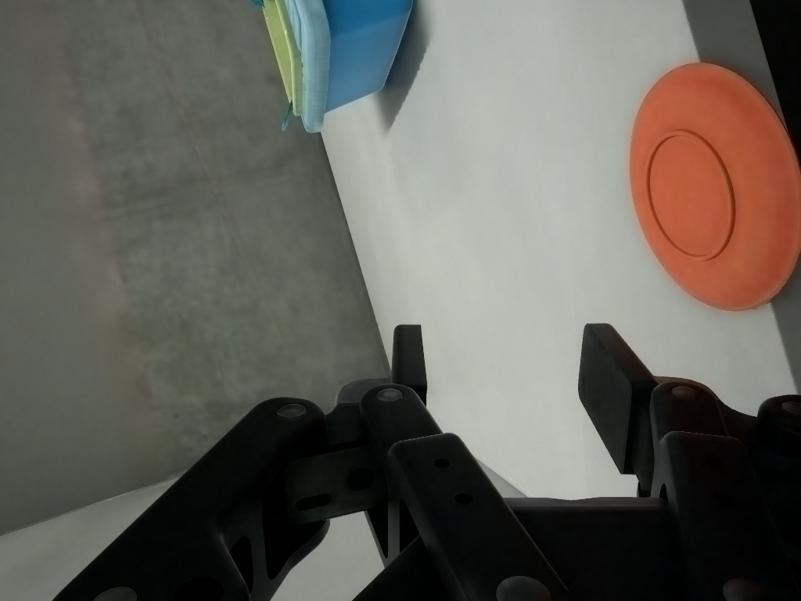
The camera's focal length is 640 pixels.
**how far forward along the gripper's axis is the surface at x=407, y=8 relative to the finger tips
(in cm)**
42.9 centimeters

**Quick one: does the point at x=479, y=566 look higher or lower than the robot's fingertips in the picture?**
lower

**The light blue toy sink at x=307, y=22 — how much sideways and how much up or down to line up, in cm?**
9.6 centimeters left and 10.3 centimeters up

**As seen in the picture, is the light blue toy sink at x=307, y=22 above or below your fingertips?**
above

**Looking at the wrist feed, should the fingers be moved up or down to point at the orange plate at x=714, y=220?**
up

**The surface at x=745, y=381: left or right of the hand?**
right

